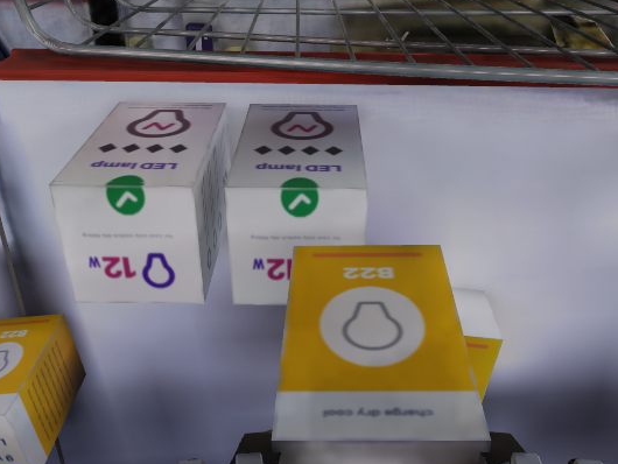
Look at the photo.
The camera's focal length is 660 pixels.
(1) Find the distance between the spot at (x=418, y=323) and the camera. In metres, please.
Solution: That's 0.215 m.
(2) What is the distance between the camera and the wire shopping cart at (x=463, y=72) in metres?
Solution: I'd estimate 0.350 m.
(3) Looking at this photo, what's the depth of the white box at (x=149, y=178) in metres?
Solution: I'd say 0.305 m.
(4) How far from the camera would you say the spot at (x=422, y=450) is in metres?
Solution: The camera is 0.174 m from the spot at (x=422, y=450).
